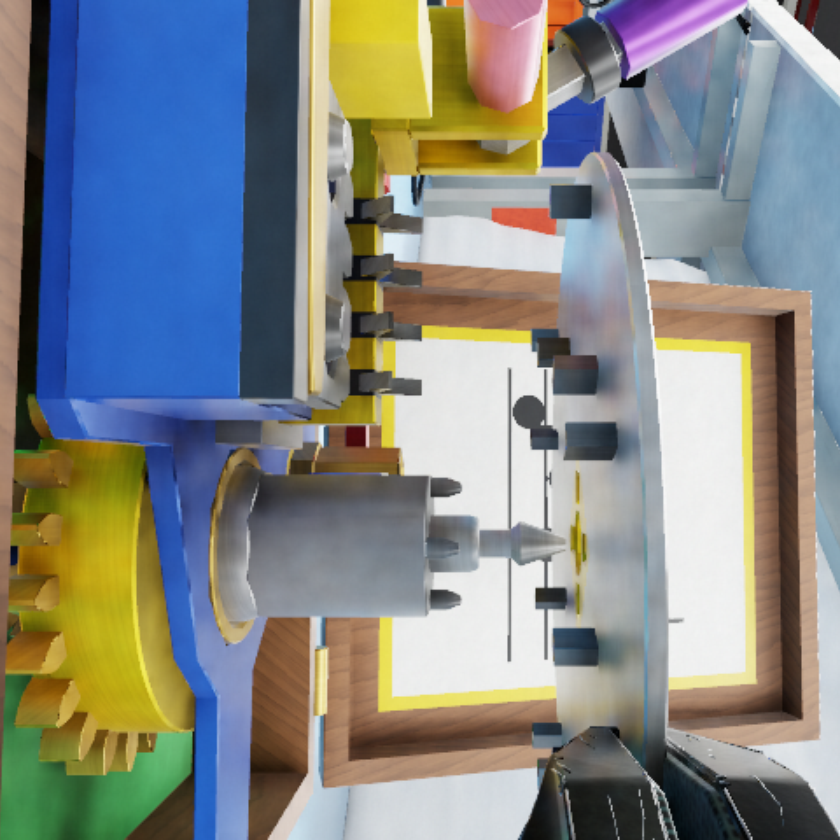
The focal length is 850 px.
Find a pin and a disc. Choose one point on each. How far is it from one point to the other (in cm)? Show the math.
Pin: pixel (511, 53), depth ≈ 12.3 cm
Disc: pixel (611, 567), depth ≈ 10.8 cm
Difference across the image ≈ 7.3 cm
Depth difference = 12.3 − 10.8 = 1.5 cm
Straight-line distance = √(difference across the image² + depth difference²) = √(7.3² + 1.5²) = 7.5 cm
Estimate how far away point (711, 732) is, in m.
0.270
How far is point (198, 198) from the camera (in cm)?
9.0
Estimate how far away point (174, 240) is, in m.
0.089
